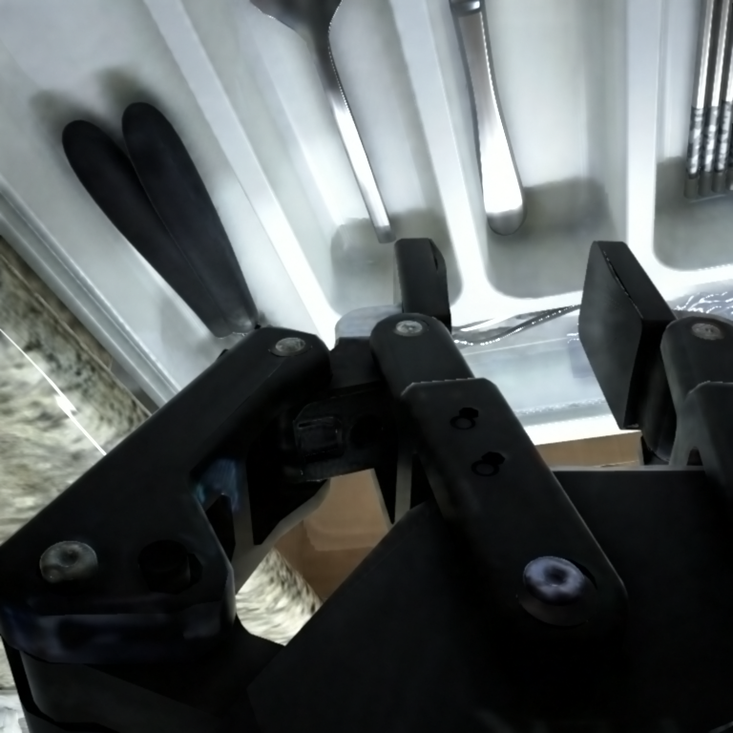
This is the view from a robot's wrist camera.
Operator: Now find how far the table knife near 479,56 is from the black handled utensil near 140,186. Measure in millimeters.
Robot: around 136 millimetres
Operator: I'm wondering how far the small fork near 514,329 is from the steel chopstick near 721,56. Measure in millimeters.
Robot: around 161 millimetres
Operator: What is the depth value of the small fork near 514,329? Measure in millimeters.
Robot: around 410 millimetres
